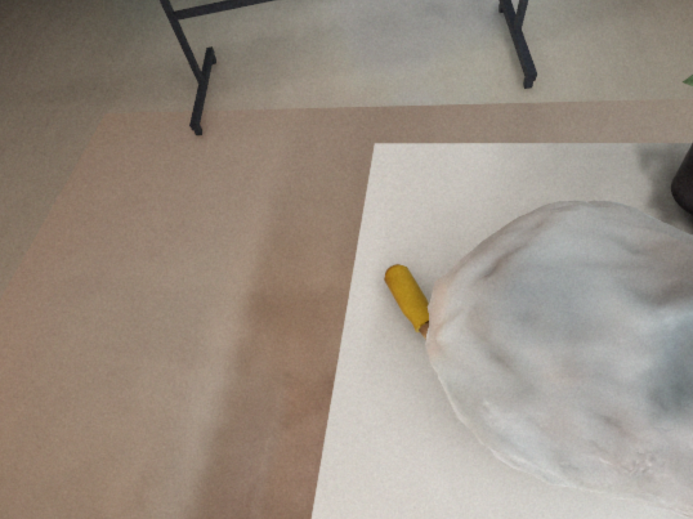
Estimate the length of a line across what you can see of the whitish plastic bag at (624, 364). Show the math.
True span: about 19.2 cm
Edges: (594, 494), (658, 220)
Span in pixels = sqrt((658 - 594)^2 + (494 - 220)^2) = 281 px
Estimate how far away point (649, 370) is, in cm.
24.9
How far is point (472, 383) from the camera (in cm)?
30.1
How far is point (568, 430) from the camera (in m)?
0.256
